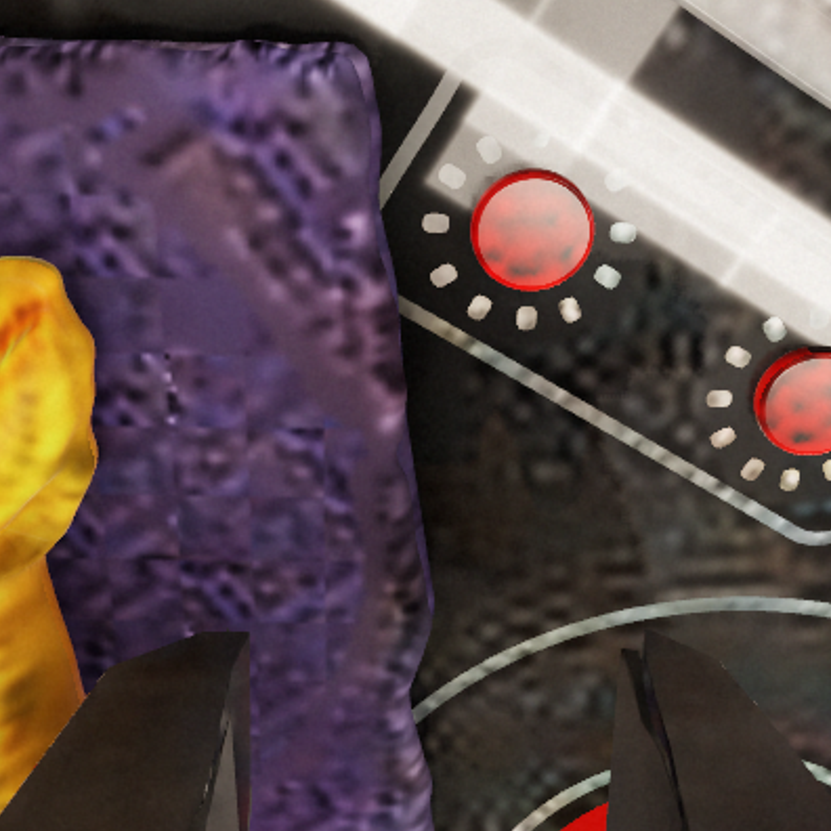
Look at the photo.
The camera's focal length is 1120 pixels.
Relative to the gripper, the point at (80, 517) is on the left.
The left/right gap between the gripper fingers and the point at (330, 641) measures 10mm to the left.
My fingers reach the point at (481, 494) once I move 7mm to the right, 10mm up and 28mm forward.
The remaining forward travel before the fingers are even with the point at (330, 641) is 17mm.
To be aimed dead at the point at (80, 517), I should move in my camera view up.
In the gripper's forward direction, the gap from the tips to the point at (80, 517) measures 17mm.
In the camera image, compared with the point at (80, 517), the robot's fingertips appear lower.
